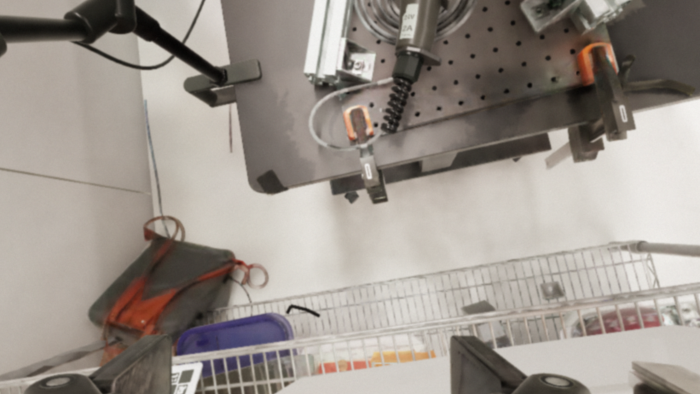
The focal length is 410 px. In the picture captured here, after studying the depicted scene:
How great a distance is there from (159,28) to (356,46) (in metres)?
0.222

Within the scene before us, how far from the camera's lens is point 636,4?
1.602 feet

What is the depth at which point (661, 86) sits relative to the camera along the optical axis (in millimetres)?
469

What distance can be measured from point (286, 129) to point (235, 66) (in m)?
0.113

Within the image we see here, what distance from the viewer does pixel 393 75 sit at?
47.2 cm

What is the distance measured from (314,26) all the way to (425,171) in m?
0.730

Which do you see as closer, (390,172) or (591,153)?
(591,153)

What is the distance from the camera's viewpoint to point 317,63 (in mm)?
492

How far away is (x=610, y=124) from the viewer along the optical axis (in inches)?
17.61

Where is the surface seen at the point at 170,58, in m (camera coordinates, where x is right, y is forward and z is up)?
(-0.253, 0.564, 0.195)

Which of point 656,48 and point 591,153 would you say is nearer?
point 656,48

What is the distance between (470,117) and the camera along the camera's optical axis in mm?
504

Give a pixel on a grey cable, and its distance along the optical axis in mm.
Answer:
[358,147], 477 mm

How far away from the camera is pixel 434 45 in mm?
508

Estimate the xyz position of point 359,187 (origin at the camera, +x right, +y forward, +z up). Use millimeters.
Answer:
(24, 1190, 28)

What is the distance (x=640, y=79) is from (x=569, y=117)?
3.20 inches

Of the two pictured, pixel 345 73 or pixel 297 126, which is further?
pixel 297 126

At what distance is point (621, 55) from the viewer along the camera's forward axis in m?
0.486
